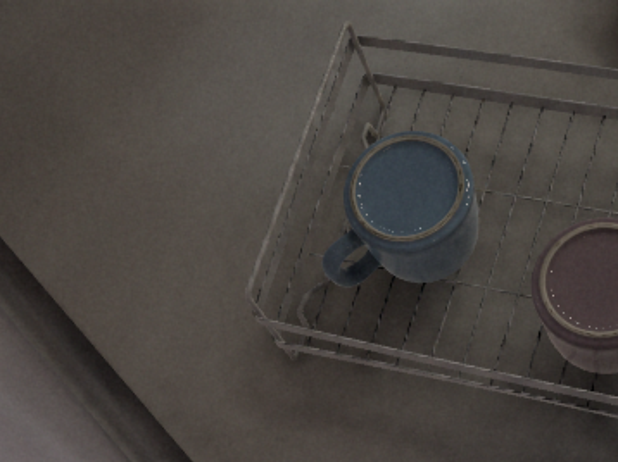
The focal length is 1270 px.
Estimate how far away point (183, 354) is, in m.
1.135
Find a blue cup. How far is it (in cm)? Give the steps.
Pixel: (404, 224)
Opposite edges: (393, 134), (402, 279)
Apparent size = sqrt((402 - 393)**2 + (279 - 134)**2) = 145 px
Actual size ~ 11.7 cm
Distance = focal length * actual size / apparent size = 1270 * 11.7 / 145 = 102.5 cm
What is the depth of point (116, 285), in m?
1.173
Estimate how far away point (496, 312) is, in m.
1.079
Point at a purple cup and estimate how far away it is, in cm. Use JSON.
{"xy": [599, 268], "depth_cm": 93.1}
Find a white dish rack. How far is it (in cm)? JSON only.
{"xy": [586, 109], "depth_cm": 106.1}
